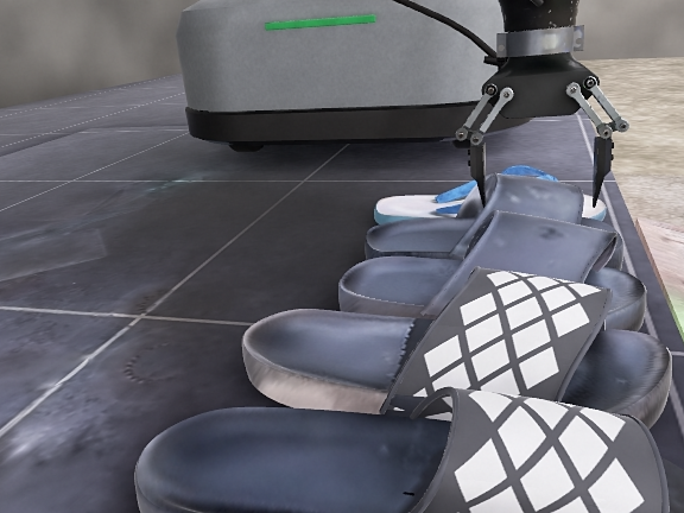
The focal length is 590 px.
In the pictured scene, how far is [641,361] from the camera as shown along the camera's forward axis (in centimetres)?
35.9

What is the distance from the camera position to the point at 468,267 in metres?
0.429

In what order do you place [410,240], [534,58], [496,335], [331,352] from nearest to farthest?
[496,335]
[331,352]
[534,58]
[410,240]

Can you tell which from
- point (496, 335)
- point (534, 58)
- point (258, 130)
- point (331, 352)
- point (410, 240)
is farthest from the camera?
point (258, 130)

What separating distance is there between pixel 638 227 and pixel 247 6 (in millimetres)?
599

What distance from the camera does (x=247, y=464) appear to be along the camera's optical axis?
1.024 feet

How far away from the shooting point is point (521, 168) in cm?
66.3

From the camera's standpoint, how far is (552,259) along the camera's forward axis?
1.357ft

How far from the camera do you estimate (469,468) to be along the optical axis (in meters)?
0.216

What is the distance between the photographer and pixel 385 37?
0.800 m

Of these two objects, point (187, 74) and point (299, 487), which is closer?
point (299, 487)

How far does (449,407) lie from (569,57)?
0.314 meters

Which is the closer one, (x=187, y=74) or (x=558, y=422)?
(x=558, y=422)

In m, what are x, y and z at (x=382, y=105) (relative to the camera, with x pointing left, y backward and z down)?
(-0.058, -0.837, -0.214)

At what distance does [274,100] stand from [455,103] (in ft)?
0.866

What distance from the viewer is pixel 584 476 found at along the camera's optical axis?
210 millimetres

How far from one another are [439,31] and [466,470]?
26.86 inches

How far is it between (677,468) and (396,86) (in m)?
0.652

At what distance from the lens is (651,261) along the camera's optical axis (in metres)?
0.538

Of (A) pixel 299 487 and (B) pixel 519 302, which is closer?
(A) pixel 299 487

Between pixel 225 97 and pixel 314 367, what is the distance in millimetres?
621

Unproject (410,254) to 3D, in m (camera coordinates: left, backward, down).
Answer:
(-0.062, -0.532, -0.002)

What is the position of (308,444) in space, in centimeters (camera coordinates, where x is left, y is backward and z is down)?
(1.8, -32.0, 10.1)
